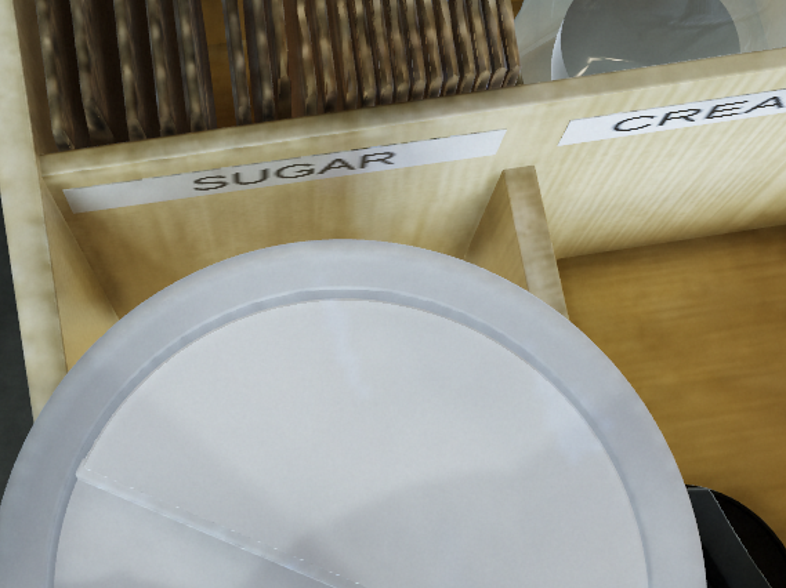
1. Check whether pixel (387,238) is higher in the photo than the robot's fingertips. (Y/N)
Y.
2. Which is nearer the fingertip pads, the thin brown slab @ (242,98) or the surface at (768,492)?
The thin brown slab @ (242,98) is closer.
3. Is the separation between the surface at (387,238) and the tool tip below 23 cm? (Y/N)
Y
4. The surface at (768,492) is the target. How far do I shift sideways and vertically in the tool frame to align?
You'd move 11.6 cm to the right and 7.2 cm down.
